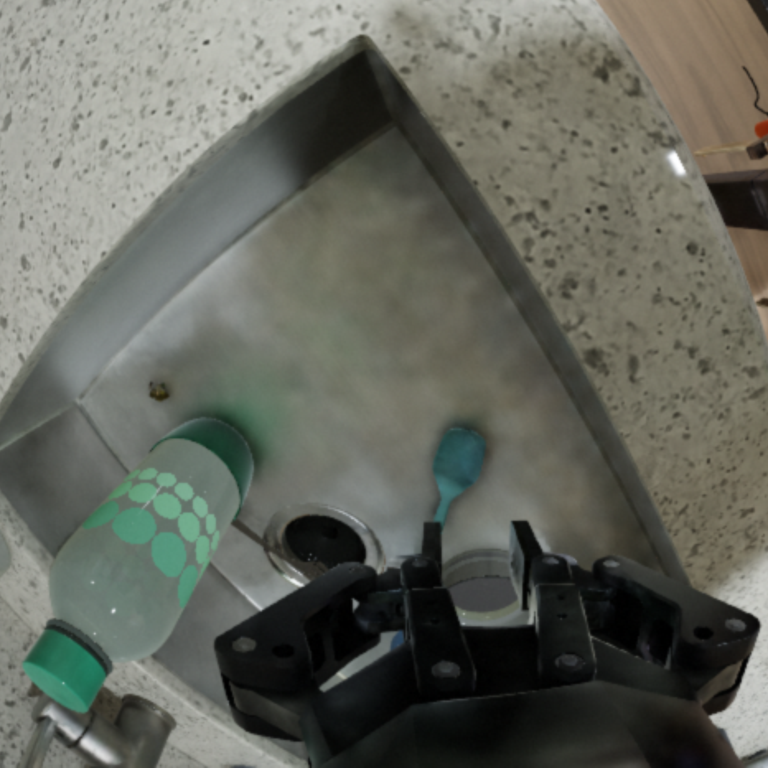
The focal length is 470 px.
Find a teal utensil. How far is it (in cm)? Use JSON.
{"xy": [457, 444], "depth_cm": 36.8}
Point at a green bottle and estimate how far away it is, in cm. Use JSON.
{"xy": [106, 577], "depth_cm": 18.4}
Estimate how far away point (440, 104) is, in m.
0.156
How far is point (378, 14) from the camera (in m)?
0.143
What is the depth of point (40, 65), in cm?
13.7
